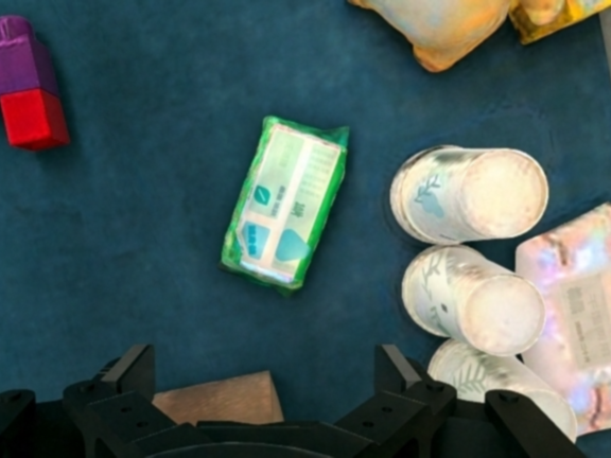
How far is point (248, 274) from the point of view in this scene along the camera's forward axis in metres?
0.354

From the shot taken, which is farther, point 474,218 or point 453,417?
point 474,218

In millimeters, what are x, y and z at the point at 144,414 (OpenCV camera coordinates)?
(-37, 43, 102)

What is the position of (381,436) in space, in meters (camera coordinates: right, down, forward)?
(0.016, 0.044, 0.096)

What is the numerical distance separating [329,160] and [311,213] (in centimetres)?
4.2

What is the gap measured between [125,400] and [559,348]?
356 millimetres

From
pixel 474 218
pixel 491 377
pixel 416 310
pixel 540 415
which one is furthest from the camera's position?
pixel 416 310

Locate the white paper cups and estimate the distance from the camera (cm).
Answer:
[512, 324], 29.5 cm

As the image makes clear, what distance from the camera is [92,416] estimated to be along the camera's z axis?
0.104 m

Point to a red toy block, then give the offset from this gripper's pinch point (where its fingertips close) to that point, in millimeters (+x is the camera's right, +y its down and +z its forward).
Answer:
[30,119], offset (-187, -135, 141)

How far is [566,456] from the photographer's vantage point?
10.0 cm

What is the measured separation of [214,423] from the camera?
0.113 metres

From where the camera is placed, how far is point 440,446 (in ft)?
0.420

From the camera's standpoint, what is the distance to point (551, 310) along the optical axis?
14.42 inches

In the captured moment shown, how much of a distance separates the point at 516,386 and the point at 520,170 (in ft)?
0.452

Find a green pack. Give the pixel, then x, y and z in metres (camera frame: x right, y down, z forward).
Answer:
(281, 197), at (-0.018, -0.024, 0.340)

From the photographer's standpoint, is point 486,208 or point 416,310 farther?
point 416,310

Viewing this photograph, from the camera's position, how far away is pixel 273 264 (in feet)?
1.116

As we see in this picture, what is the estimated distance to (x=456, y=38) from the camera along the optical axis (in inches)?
12.39

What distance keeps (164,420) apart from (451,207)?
0.227 meters
